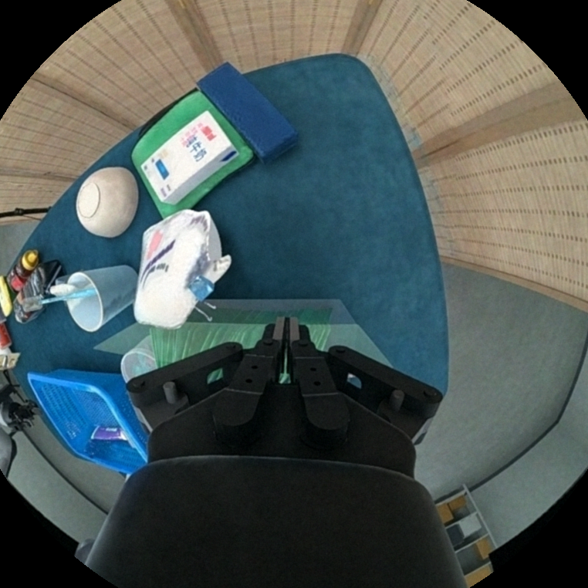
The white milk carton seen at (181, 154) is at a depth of 22.4 cm.
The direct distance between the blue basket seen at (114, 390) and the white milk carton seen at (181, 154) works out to 38.6 cm.
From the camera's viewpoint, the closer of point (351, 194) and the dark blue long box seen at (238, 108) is the dark blue long box seen at (238, 108).
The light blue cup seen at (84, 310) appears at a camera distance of 24.5 cm.
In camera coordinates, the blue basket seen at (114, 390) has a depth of 30.2 cm.
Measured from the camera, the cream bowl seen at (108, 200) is 23.6 cm away.
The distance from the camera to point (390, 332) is 34.8 cm.
